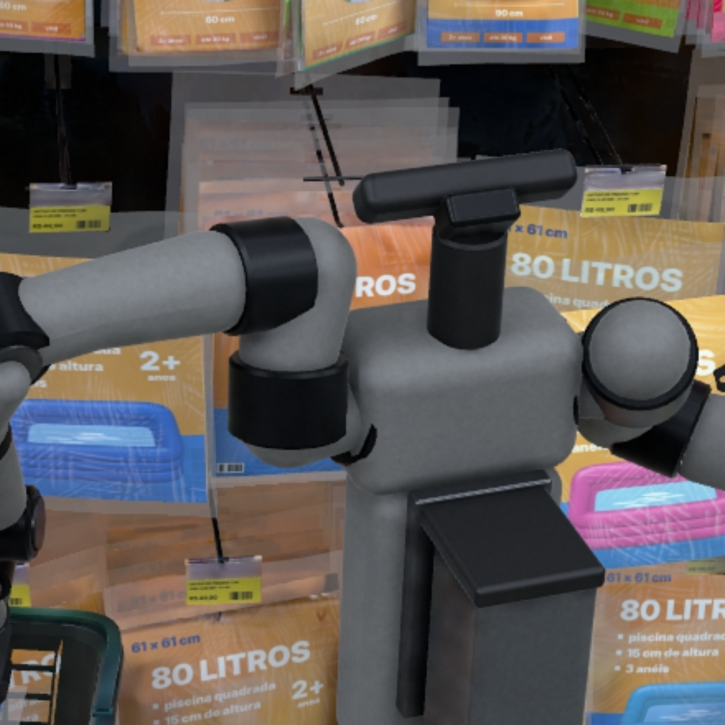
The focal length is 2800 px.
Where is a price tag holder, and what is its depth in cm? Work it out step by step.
Pixel: (88, 200)
Opposite edges: (29, 208), (110, 206)
Span in pixels = sqrt((110 - 29)^2 + (208 - 206)^2) = 81 px
Actual span: about 7.7 cm
Depth = focal length * actual span / span in pixels = 2800 * 7.7 / 81 = 266.2 cm
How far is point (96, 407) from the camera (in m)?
2.82
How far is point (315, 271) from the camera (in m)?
2.15
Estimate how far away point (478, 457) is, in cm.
226.9
